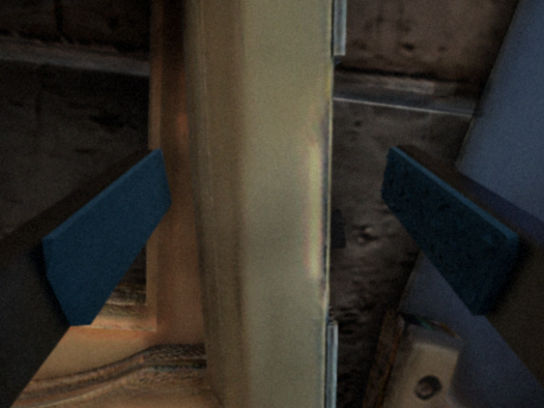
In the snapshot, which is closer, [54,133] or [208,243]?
[208,243]

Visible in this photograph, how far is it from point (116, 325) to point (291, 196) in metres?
0.107

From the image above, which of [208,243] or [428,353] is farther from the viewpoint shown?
[428,353]

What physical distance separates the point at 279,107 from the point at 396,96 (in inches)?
4.03

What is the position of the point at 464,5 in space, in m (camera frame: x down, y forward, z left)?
(-0.090, 0.130, -0.087)

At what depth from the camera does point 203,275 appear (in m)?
0.101

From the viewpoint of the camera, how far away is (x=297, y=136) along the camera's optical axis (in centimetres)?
8.7

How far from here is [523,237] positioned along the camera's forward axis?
0.047m

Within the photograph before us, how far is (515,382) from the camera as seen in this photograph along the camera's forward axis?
0.158 meters

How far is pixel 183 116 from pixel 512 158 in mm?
150

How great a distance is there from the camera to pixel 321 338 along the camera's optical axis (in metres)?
0.099

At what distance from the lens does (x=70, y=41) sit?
136 mm

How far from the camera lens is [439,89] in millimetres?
140

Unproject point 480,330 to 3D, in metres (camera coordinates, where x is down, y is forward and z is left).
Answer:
(0.066, 0.152, -0.108)

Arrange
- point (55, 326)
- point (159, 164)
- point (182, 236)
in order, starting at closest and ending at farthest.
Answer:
point (55, 326), point (159, 164), point (182, 236)

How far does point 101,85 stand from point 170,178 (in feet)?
0.212

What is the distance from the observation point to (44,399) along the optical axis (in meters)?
0.126

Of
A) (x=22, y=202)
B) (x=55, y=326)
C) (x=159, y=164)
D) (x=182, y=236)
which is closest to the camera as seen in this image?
(x=55, y=326)

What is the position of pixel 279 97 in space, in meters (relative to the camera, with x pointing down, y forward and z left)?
(-0.031, 0.085, -0.002)

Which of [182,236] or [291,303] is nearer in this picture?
[291,303]

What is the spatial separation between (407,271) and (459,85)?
0.096 meters

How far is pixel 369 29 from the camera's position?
0.132 metres

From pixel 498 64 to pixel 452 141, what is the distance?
0.036m
